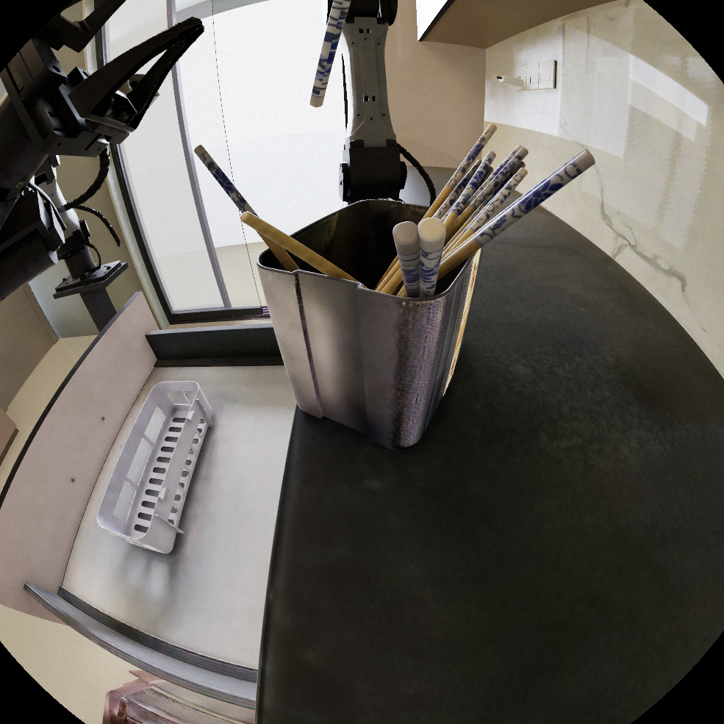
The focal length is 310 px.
Query: Which is the closer of the two, the chopstick located at (336, 10) or the slotted plastic tray located at (152, 539)?
Result: the chopstick
Query: depth of the surface at (229, 186)
Result: approximately 154 mm
Query: What distance is there between the slotted plastic tray located at (152, 539) and the chopstick located at (336, 10)?
Result: approximately 472 mm
